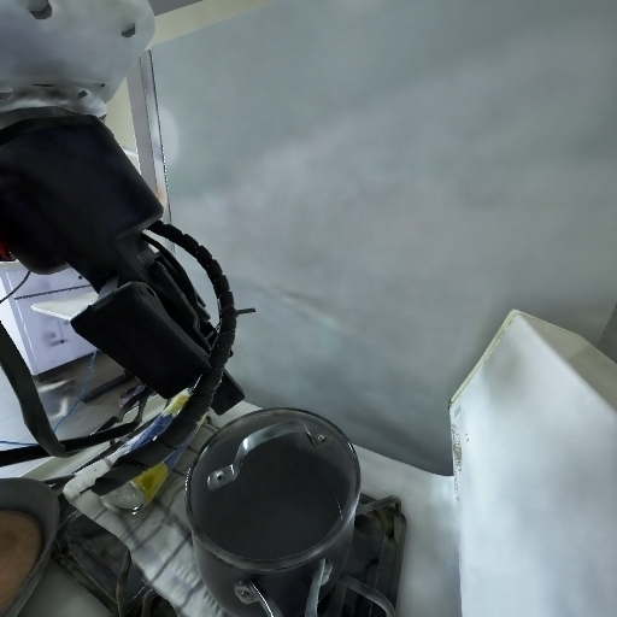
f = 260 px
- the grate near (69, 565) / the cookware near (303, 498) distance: 27.3 cm
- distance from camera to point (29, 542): 27.7 cm
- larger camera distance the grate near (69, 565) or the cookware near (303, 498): the grate
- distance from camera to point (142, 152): 50.6 cm
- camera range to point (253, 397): 56.0 cm
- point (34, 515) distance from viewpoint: 30.5 cm
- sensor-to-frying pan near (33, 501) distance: 31.0 cm
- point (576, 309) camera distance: 29.0 cm
